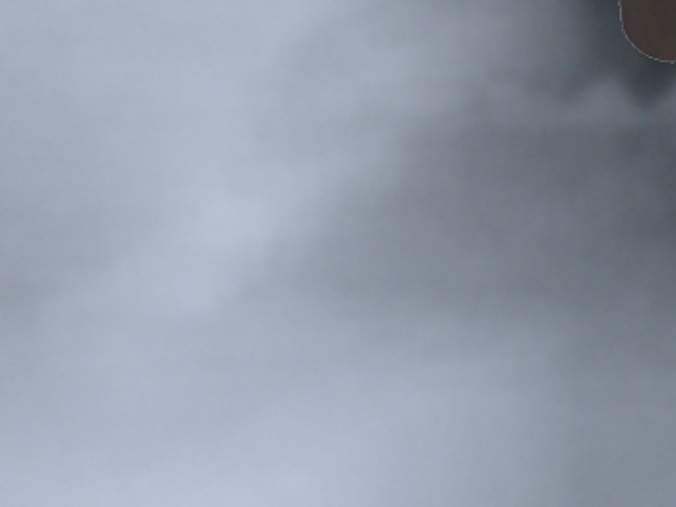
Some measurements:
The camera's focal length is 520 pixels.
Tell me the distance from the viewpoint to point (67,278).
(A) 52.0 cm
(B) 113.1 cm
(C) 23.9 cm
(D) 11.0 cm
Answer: D
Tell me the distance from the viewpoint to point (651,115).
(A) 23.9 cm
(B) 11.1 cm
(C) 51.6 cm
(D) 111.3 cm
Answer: B
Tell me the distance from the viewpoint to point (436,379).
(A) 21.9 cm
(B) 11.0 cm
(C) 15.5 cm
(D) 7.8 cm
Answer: B
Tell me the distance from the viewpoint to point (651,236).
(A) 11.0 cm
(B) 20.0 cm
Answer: A
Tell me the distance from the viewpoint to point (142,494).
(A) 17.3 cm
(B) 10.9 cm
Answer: B
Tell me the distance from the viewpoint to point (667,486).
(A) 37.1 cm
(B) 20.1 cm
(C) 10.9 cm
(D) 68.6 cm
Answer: C
